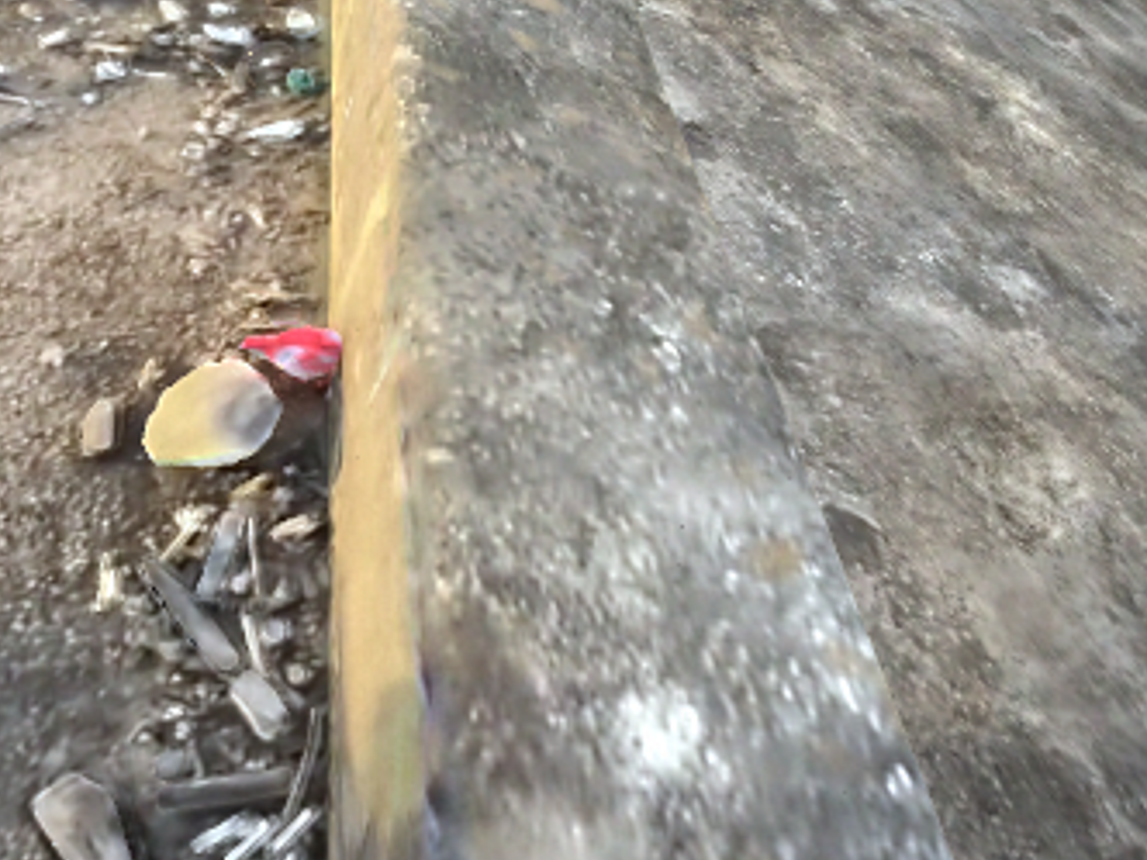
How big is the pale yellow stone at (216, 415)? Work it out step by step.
Actual span: about 11.2 cm
Edge pixels: (152, 459), (268, 381)
Span in the image = sqrt((268 - 152)^2 + (459 - 381)^2) = 140 px
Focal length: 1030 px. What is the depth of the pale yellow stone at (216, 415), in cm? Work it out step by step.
Depth = focal length * actual span / span in the image = 1030 * 11.2 / 140 = 82.4 cm
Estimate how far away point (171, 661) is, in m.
0.706
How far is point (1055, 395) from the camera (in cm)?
90.8
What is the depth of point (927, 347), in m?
0.894
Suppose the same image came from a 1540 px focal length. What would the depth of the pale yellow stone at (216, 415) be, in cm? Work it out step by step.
Depth = focal length * actual span / span in the image = 1540 * 11.2 / 140 = 123.2 cm
